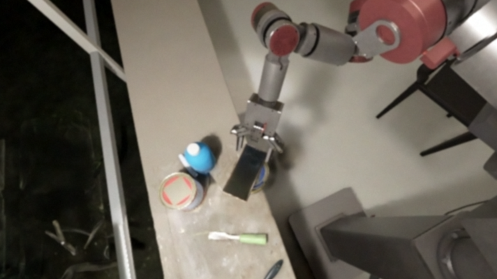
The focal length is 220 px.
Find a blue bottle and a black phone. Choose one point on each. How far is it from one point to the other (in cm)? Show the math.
Blue bottle: pixel (209, 163), depth ≈ 72.5 cm
Black phone: pixel (248, 167), depth ≈ 66.7 cm
Offset across the image ≈ 13.6 cm
Depth offset = 72.5 - 66.7 = 5.8 cm
Distance = √(offset across the image² + depth offset²) = √(13.6² + 5.8²) = 14.8 cm
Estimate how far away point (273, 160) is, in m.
1.39
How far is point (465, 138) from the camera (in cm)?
114.8
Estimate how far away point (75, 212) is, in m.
1.39
